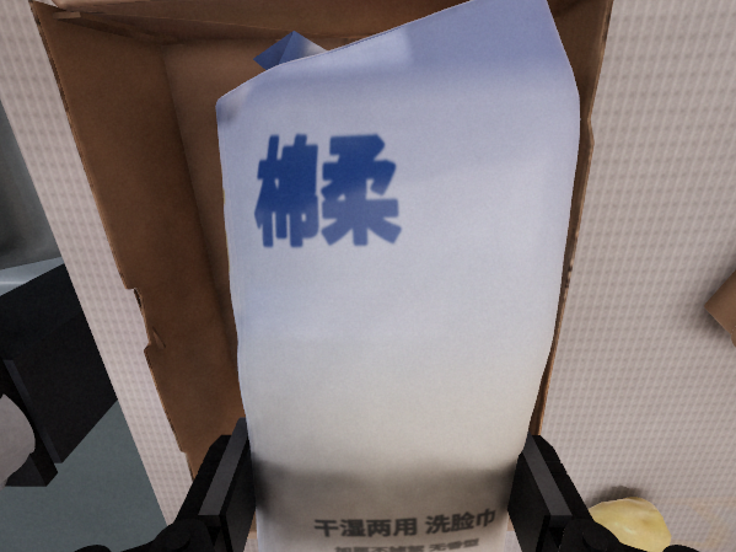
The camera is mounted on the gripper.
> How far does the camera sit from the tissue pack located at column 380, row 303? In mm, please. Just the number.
92
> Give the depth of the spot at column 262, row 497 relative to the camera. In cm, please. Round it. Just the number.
11
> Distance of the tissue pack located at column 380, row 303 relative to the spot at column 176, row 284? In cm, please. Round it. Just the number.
23
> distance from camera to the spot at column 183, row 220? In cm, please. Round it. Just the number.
30
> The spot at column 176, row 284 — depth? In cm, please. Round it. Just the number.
28
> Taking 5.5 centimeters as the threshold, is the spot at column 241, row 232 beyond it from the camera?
yes
